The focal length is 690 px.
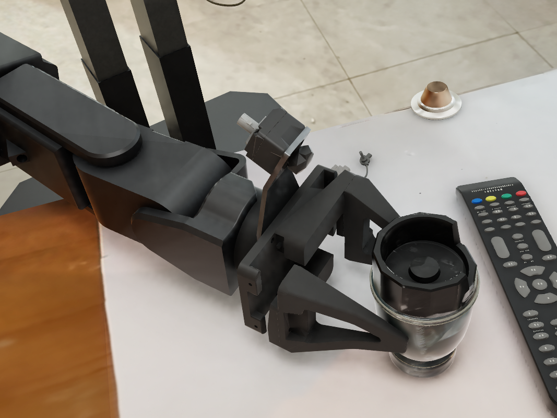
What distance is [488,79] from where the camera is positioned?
6.053 feet

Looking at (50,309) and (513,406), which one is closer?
(513,406)

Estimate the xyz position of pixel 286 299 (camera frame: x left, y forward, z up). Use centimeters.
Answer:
(-0.4, 39.1, -5.1)

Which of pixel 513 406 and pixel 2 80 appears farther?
pixel 2 80

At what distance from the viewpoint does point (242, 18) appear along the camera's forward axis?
2.244 m

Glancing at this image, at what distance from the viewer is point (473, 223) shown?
503 millimetres

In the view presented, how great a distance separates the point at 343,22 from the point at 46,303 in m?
1.791

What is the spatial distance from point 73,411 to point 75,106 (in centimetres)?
21.5

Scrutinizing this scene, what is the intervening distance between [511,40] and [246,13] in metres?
0.843

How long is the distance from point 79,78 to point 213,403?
1.836 m

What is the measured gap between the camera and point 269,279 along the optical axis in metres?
0.438

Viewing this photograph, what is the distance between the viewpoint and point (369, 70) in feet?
6.378

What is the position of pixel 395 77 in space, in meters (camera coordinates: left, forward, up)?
(-0.325, 1.905, 0.363)

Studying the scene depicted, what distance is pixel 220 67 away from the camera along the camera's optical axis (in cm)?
205.5

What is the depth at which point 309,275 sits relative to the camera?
396 millimetres

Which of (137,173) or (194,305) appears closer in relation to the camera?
(137,173)

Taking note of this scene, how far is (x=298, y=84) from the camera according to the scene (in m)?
1.940
